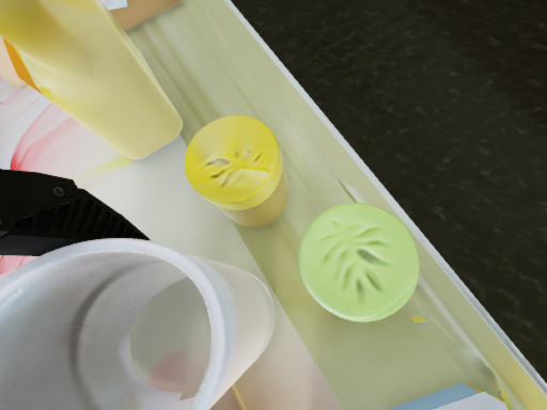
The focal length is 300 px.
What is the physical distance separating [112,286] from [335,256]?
0.142 meters

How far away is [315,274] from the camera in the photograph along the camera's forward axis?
165mm

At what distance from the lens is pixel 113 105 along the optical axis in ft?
0.735

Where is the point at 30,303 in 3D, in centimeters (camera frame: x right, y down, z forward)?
(-12.2, 5.0, 15.1)

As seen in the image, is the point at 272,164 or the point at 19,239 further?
the point at 272,164

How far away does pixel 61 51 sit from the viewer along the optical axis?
0.558ft

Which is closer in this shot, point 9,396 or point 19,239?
point 19,239

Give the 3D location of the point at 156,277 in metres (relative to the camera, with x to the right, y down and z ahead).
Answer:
(-0.084, 0.052, 0.216)

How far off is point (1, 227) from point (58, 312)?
8.5 centimetres

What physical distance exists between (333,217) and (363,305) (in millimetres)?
50

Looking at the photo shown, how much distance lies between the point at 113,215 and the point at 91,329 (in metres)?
0.102

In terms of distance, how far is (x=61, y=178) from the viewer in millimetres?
135

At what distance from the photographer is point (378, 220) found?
169mm

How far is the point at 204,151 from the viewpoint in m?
0.199

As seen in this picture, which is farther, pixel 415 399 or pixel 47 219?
pixel 415 399

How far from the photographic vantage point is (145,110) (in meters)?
0.244

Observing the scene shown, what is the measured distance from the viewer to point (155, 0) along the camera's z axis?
1.107 feet
